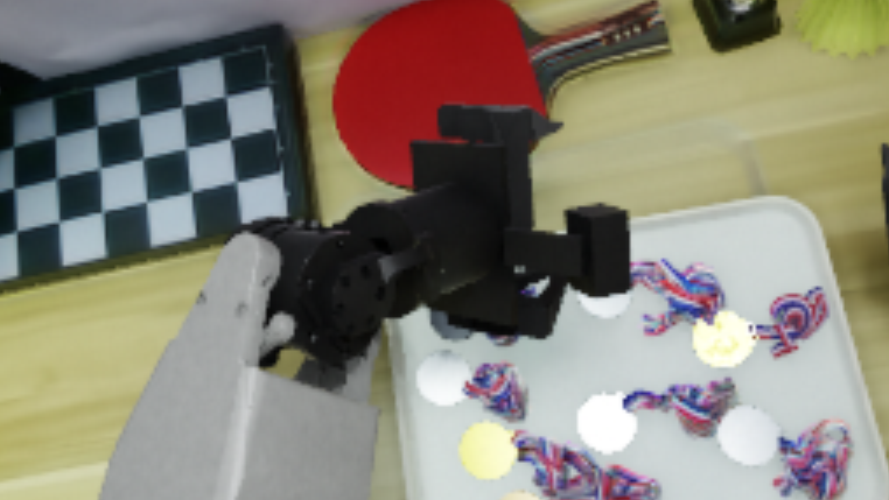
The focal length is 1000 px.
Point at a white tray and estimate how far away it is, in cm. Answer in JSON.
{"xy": [449, 498], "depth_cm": 70.6}
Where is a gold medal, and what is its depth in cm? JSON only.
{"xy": [554, 484], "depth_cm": 66.9}
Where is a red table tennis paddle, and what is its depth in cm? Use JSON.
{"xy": [456, 50], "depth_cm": 81.2}
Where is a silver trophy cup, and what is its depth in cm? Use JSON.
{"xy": [750, 1], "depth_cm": 74.7}
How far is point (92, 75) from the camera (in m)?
0.840
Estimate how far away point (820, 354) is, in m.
0.691
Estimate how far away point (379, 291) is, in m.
0.475
